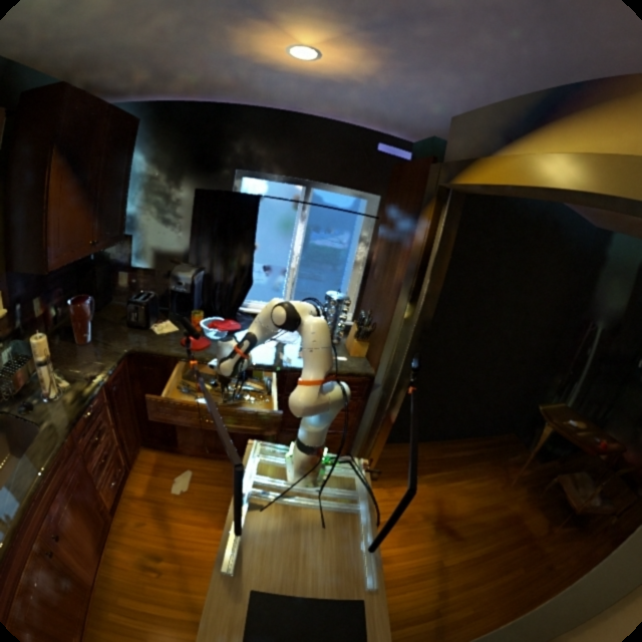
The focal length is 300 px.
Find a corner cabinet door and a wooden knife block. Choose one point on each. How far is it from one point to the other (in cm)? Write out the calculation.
Corner cabinet door: pixel (126, 428), depth ≈ 153.9 cm
Wooden knife block: pixel (363, 328), depth ≈ 187.3 cm
Gap across the image ≈ 160.1 cm
Depth gap = 187.3 − 153.9 = 33.4 cm
Straight-line distance = √(gap across the image² + depth gap²) = √(160.1² + 33.4²) = 163.5 cm
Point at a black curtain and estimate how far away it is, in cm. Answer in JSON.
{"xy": [227, 246], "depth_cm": 191.6}
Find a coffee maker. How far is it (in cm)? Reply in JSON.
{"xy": [188, 301], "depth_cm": 187.8}
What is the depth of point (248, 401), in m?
1.536
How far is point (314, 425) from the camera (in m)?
1.093
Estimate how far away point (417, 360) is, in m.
1.324
